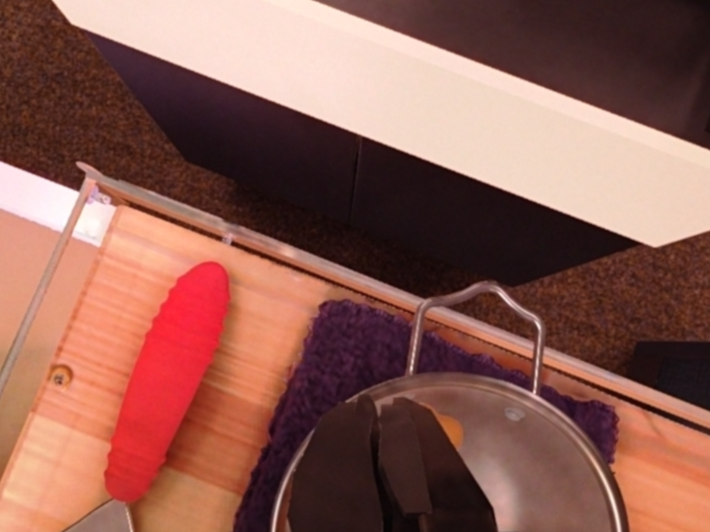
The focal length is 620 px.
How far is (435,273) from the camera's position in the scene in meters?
0.75

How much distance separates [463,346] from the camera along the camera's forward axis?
0.21 metres

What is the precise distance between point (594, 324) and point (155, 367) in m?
0.66

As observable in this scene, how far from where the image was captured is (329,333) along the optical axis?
198 millimetres

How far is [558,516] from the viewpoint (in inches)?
7.26

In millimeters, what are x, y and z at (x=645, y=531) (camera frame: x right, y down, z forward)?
(97, 89, 205)

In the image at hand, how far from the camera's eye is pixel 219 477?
0.20 m

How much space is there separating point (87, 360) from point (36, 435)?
0.098 feet

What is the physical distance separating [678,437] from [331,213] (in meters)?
0.47

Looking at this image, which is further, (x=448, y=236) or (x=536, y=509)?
(x=448, y=236)

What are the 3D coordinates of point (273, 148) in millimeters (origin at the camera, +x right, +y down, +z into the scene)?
(-65, -92, 495)

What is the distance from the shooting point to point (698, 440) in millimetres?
210

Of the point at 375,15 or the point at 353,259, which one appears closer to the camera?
the point at 375,15

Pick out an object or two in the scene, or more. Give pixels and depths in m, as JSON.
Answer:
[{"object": "spoon", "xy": [153, 393], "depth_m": 0.191}]

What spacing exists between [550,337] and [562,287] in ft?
0.20

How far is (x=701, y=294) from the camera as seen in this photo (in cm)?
75.7

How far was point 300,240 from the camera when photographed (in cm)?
74.9

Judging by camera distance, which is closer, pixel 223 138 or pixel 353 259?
pixel 223 138
